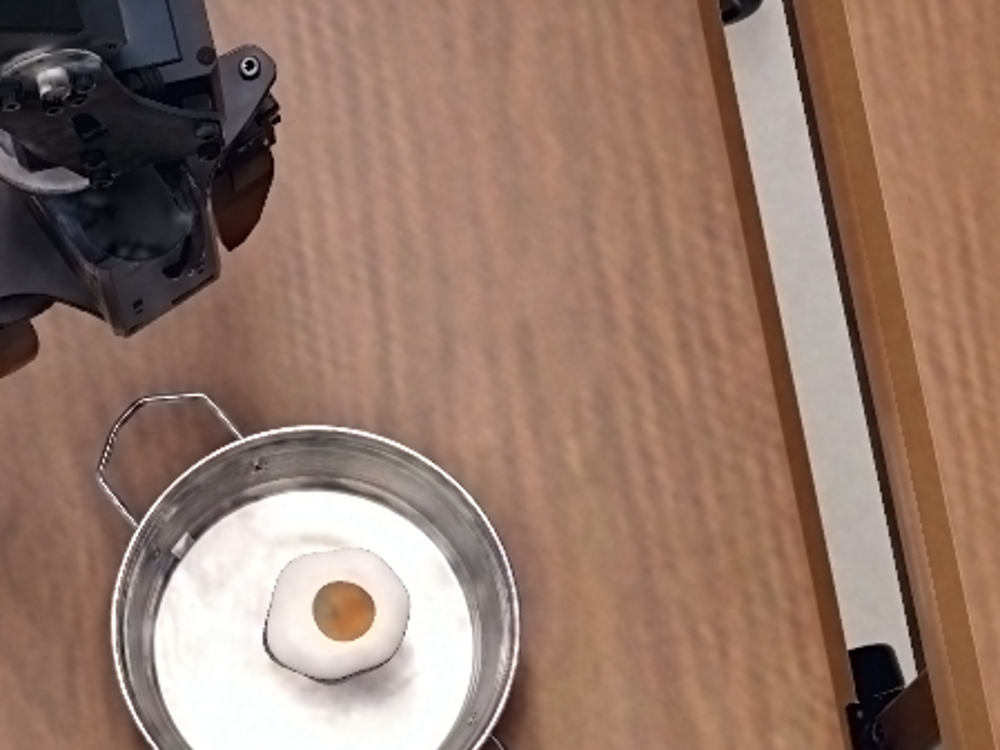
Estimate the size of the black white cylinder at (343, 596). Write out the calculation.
Physical size: about 3.5 cm
Edges: (316, 680), (360, 547)
Apparent size = sqrt((360 - 316)^2 + (680 - 547)^2) = 140 px
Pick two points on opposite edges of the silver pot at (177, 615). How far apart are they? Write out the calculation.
Physical size: about 10.2 cm
Edges: (111, 649), (520, 615)
Apparent size = sqrt((520 - 111)^2 + (649 - 615)^2) = 410 px
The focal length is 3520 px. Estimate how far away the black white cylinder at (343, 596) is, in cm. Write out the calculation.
Distance = focal length * physical size / apparent size = 3520 * 3.5 / 140 = 88.0 cm
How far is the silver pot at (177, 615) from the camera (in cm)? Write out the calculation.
Distance = focal length * physical size / apparent size = 3520 * 10.2 / 410 = 87.6 cm
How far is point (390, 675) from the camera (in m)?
0.900
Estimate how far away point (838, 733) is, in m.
0.908
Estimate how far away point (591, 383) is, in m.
0.922
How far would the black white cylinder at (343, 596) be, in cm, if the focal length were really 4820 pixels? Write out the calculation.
Distance = focal length * physical size / apparent size = 4820 * 3.5 / 140 = 120.5 cm
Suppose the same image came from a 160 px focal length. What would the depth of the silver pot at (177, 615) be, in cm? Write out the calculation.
Distance = focal length * physical size / apparent size = 160 * 10.2 / 410 = 4.0 cm
